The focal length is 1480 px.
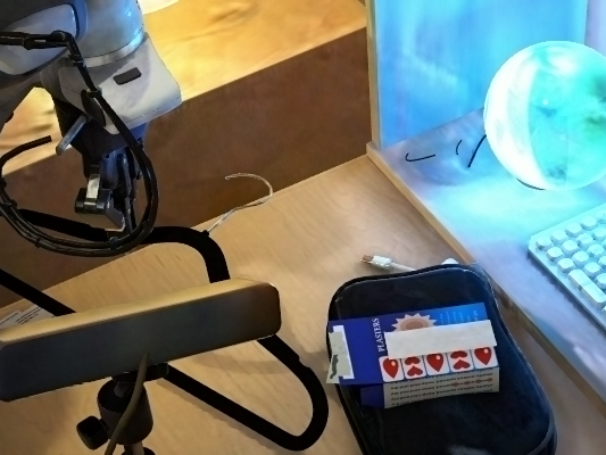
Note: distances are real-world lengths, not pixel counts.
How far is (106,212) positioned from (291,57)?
1.905ft

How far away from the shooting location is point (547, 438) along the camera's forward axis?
47.16 inches

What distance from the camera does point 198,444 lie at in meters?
1.284

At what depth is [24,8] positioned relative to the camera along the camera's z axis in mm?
1036

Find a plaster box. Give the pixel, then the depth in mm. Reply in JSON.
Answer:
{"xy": [349, 349], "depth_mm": 1228}

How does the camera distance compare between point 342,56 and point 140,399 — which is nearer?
point 140,399

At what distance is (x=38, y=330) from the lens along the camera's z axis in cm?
72.7

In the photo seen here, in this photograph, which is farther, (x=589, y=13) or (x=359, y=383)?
(x=589, y=13)

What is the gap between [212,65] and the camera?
5.689 feet

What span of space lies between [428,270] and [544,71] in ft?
0.716

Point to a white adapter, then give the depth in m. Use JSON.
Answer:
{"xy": [373, 261], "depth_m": 1.420}

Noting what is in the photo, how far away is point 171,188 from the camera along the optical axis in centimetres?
175.8

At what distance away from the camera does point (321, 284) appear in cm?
141.2

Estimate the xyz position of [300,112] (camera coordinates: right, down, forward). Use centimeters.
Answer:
(-0.3, -14.0, 179.3)

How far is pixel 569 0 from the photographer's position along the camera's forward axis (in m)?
1.520

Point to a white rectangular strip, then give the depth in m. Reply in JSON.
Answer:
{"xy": [467, 333], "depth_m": 1.231}

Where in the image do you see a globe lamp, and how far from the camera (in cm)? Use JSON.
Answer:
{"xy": [573, 107], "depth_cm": 136.7}

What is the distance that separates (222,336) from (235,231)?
691mm

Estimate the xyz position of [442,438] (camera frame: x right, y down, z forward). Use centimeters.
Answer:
(11.4, 17.2, 120.2)

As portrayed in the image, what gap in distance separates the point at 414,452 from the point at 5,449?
364 millimetres

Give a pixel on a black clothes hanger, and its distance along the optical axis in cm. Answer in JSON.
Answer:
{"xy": [300, 369], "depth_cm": 118.2}
